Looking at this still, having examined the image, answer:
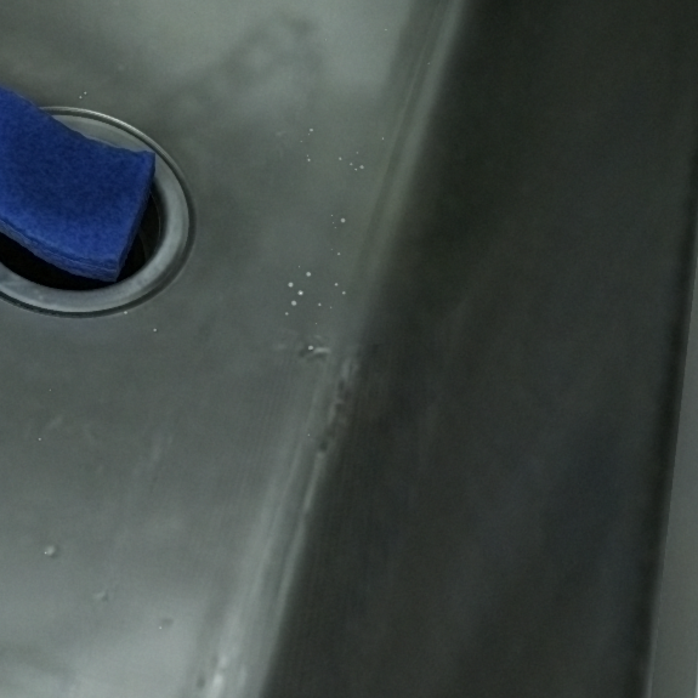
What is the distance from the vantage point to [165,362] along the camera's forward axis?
48.3 centimetres

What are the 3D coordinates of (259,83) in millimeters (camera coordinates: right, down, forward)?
(-49, -143, 574)

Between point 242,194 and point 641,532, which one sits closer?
point 641,532

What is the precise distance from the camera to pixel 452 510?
386 mm

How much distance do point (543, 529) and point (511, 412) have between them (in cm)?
7.2

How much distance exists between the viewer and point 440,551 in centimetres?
38.0

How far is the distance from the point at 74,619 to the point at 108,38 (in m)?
0.308

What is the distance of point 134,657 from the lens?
0.413m

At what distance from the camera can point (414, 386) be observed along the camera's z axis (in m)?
0.482

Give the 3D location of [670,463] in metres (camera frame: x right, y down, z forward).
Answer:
(0.079, 0.028, 0.259)

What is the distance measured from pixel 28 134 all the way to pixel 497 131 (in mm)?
236

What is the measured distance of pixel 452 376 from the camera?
45.7 cm

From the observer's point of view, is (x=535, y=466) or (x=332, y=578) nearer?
(x=535, y=466)

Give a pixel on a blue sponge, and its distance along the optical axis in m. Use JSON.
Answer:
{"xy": [39, 165], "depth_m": 0.491}

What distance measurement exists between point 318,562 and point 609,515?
0.198m

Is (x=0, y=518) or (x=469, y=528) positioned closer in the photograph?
(x=469, y=528)

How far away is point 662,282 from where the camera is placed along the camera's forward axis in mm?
299

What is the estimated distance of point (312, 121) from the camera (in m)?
0.570
